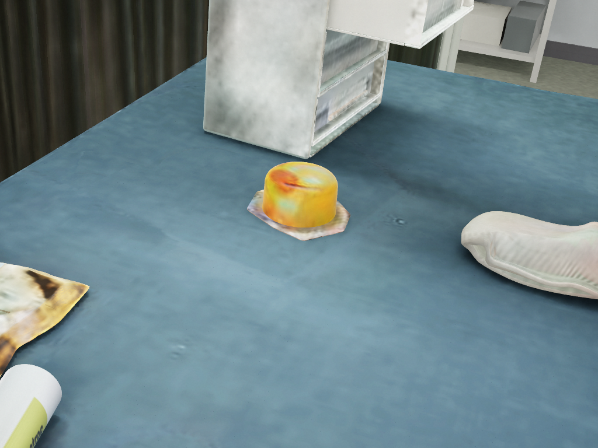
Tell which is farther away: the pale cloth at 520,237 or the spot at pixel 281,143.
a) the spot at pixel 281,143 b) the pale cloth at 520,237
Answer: a
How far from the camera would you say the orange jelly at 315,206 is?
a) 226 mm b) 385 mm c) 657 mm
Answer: c
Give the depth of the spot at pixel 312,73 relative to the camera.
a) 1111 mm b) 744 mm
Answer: b
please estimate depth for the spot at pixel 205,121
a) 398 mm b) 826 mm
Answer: b
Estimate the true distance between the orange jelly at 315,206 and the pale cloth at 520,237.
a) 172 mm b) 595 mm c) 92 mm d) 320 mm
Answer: a
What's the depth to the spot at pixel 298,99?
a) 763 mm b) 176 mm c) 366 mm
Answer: a
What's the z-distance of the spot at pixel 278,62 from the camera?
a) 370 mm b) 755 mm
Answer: b
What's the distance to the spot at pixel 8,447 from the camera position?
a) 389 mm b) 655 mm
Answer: a
